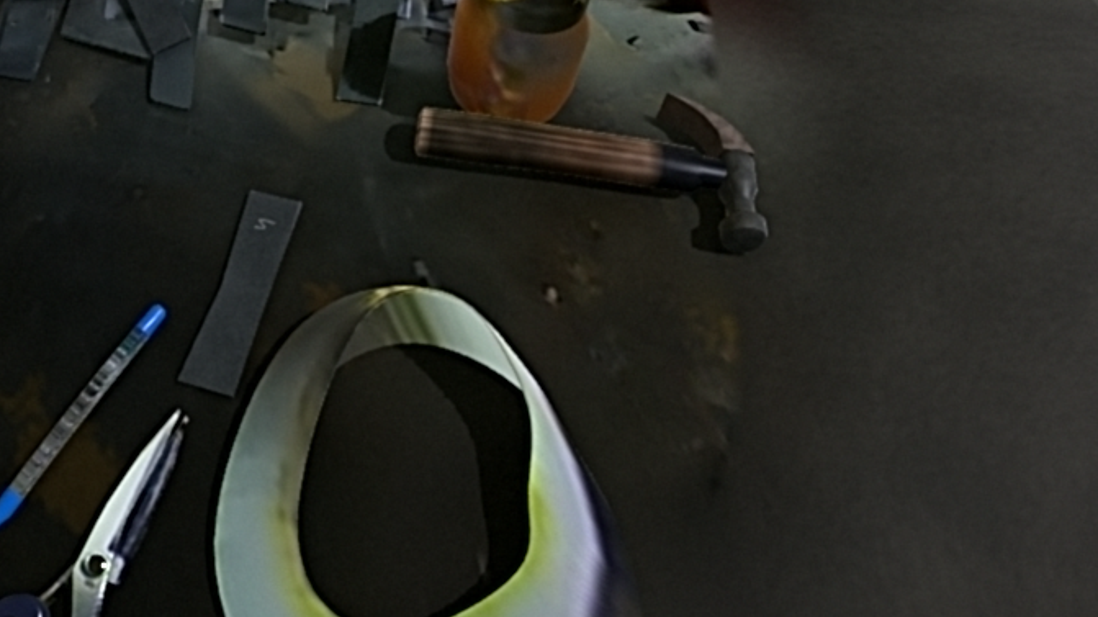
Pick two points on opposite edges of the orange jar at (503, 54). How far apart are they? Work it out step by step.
Real size ≈ 7.2 cm
Endpoints: (450, 42), (577, 73)
Apparent size = √((577 − 450)² + (73 − 42)²) = 131 px
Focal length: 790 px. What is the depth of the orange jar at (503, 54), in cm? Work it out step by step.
Distance = focal length × real size ÷ apparent size = 790 × 7.2 ÷ 131 = 43.4 cm
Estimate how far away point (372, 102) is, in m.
0.45
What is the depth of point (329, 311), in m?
0.36
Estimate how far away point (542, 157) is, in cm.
42.7
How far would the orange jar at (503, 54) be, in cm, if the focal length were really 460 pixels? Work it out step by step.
Distance = focal length × real size ÷ apparent size = 460 × 7.2 ÷ 131 = 25.3 cm
